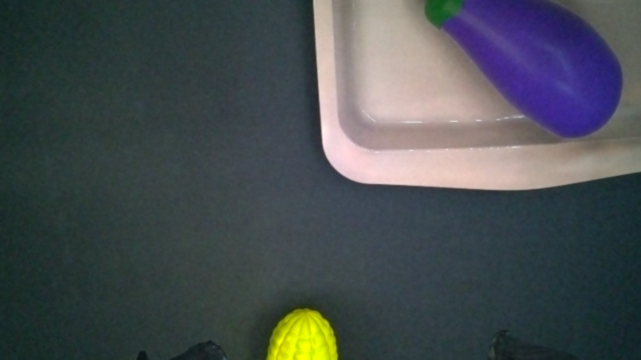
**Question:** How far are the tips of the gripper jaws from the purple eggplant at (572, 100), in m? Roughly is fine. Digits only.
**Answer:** 0.13

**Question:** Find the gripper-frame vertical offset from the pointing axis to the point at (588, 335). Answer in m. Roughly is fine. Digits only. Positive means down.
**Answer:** 0.10

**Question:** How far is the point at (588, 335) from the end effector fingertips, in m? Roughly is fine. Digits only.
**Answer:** 0.21

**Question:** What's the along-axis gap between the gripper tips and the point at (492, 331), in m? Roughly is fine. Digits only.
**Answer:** 0.14

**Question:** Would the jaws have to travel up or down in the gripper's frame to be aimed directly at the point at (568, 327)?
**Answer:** down

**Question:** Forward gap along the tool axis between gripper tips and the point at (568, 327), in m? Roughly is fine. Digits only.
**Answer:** 0.15

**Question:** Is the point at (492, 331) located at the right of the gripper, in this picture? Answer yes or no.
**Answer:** Yes

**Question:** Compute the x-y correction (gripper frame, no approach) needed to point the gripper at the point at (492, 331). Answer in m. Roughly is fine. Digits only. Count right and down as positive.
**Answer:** (0.07, 0.09)

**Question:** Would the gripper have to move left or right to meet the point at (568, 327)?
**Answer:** right

